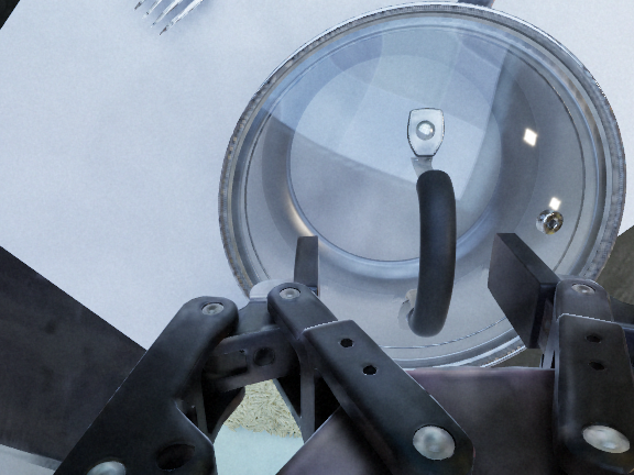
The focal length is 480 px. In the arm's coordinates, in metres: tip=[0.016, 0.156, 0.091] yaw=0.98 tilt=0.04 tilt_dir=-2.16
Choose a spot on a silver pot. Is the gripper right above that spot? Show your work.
Silver pot: at (426, 6)
Going straight down, the gripper lands at: (393, 222)
Offset right in the image: about 0.009 m
Offset up in the image: about 0.081 m
Image right, in the arm's axes = (cos(yaw), sin(yaw)) = (cos(0.98), sin(0.98)) = (0.557, 0.830)
Image up, in the arm's axes = (-sin(yaw), cos(yaw)) = (-0.830, 0.557)
Move = offset right * image right + offset up * image up = 0.009 * (0.557, 0.830) + 0.081 * (-0.830, 0.557) = (-0.062, 0.053) m
New position = tip + move = (0.016, 0.156) + (-0.062, 0.053) = (-0.046, 0.209) m
Distance to move = sqrt((-0.062)^2 + 0.053^2) = 0.082 m
Lined up (within 0.02 m)? 0.082 >= 0.02, so no
